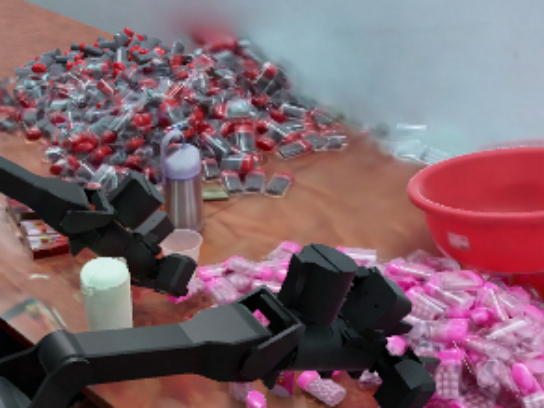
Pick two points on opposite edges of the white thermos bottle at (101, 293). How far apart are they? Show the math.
Real size ≈ 6.6 cm
Edges: (82, 295), (130, 292)
Size in the image = √((130 - 82)² + (295 - 292)²) = 48 px
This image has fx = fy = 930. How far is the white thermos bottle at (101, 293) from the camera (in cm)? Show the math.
Depth = focal length × real size / size in the image = 930 × 6.6 / 48 = 127.9 cm
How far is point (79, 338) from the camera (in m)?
0.845
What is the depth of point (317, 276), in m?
0.891
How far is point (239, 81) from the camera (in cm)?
200.2
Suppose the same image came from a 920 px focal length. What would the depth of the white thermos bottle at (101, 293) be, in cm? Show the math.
Depth = focal length × real size / size in the image = 920 × 6.6 / 48 = 126.5 cm
